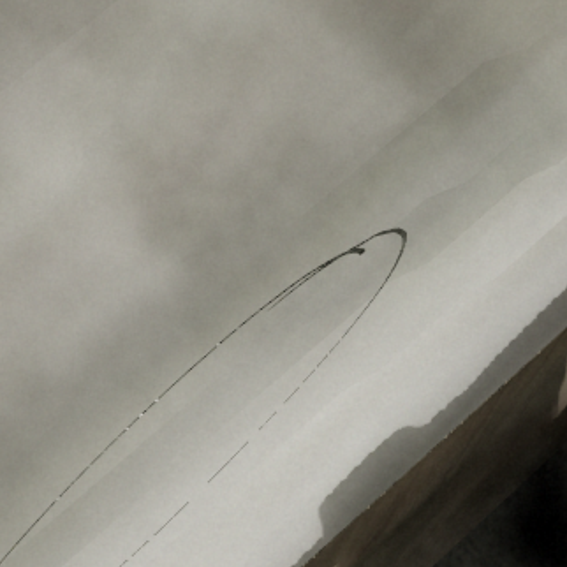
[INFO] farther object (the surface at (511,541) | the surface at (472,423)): the surface at (511,541)
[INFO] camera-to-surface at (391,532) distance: 5ft
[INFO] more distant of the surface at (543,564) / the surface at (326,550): the surface at (543,564)
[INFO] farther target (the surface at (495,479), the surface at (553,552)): the surface at (553,552)
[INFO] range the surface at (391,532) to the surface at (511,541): 2ft
